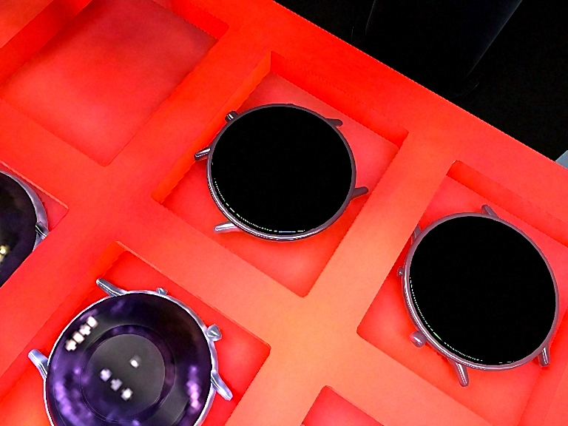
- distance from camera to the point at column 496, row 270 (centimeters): 13
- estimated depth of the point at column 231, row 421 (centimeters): 12
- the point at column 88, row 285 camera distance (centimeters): 13
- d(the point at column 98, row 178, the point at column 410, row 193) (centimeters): 9
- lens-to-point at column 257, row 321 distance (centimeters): 12
